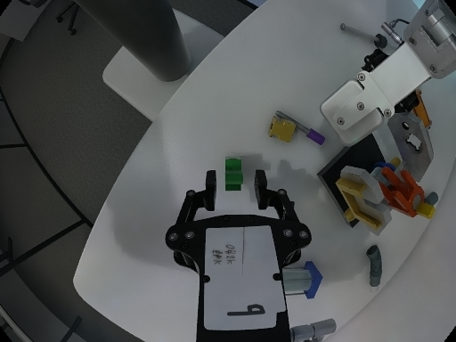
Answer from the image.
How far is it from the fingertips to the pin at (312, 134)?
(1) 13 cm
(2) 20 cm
1
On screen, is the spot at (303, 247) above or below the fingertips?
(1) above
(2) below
2
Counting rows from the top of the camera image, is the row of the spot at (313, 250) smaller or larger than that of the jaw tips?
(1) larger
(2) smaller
1
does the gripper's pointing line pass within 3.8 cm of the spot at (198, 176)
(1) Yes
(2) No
2
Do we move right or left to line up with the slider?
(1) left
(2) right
2
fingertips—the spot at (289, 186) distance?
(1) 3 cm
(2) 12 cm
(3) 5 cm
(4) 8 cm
2
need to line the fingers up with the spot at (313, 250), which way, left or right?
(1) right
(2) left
1
